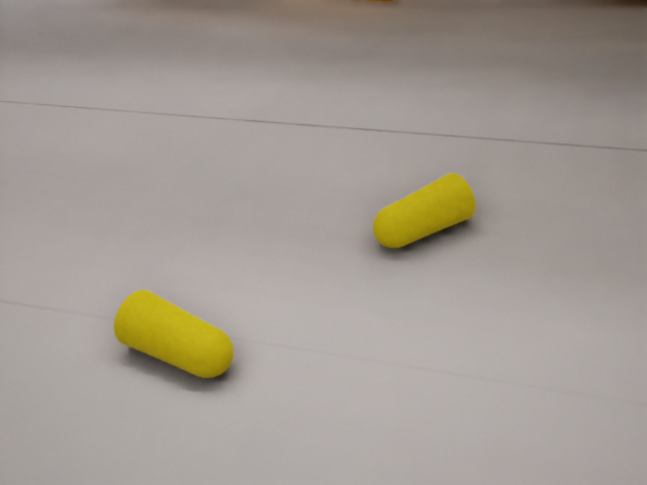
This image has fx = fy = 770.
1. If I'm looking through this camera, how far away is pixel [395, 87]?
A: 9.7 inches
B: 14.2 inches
A
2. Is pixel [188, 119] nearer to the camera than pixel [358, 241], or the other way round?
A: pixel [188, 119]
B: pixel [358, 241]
B
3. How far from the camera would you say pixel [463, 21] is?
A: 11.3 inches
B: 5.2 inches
A
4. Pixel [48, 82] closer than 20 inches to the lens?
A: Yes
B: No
A
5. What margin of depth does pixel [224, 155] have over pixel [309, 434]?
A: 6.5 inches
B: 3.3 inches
B
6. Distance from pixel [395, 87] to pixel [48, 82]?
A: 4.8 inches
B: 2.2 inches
A
